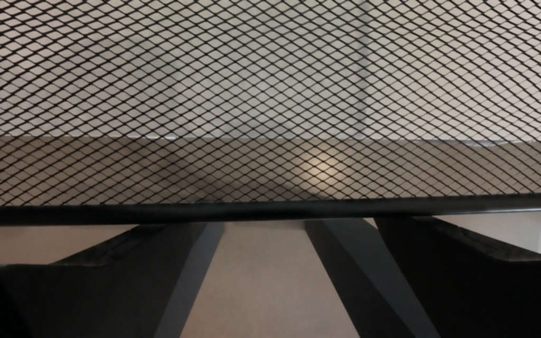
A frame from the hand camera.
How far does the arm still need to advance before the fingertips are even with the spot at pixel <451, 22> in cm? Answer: 10.2 cm
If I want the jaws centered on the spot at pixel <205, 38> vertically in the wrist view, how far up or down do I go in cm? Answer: Up 9.2 cm
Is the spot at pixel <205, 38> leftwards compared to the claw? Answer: Yep
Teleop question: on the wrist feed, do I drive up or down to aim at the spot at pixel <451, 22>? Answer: Up
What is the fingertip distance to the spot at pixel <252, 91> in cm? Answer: 10.4 cm
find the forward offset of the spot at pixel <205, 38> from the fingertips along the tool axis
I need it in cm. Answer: 9.3 cm
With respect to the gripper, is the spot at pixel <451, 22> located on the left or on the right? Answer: Right
